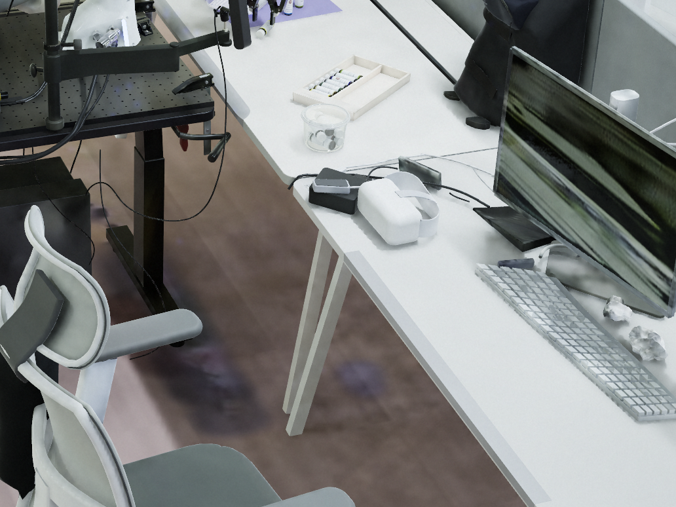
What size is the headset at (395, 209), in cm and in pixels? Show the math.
True size ≈ 16.2 cm
Opposite edges: (367, 220), (432, 196)
Apparent size = √((432 − 367)² + (220 − 196)²) = 69 px
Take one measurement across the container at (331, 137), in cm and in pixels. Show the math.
True size ≈ 9.8 cm
Opposite edges: (303, 135), (344, 138)
Apparent size = √((344 − 303)² + (138 − 135)²) = 41 px
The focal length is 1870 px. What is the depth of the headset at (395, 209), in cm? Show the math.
Depth = focal length × true size / apparent size = 1870 × 16.2 / 69 = 439.0 cm
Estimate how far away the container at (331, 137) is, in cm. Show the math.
Depth = focal length × true size / apparent size = 1870 × 9.8 / 41 = 447.0 cm
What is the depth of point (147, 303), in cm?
516.0
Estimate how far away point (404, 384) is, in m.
4.949
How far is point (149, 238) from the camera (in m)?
5.117
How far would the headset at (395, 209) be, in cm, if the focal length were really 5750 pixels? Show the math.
Depth = focal length × true size / apparent size = 5750 × 16.2 / 69 = 1350.0 cm
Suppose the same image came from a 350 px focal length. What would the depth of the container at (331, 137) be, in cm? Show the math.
Depth = focal length × true size / apparent size = 350 × 9.8 / 41 = 83.7 cm
